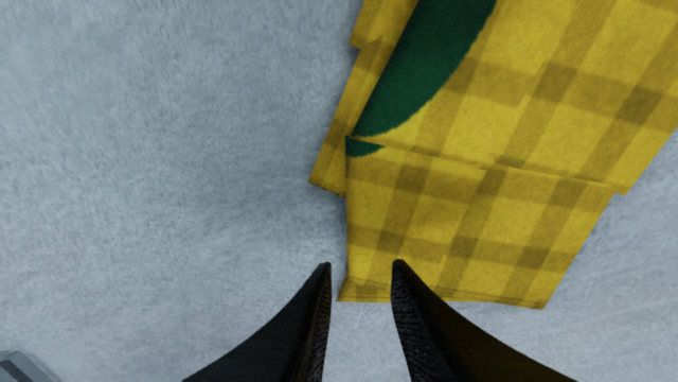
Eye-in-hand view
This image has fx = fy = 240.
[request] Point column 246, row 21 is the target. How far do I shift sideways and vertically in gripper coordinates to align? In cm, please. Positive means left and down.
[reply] 5.6, -11.4
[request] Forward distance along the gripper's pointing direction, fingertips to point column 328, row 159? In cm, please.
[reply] 3.5
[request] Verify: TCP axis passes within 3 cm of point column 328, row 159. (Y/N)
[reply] N
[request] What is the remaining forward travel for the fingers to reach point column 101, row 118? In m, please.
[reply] 0.044
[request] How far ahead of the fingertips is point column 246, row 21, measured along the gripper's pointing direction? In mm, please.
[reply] 41
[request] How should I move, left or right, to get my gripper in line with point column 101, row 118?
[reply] left
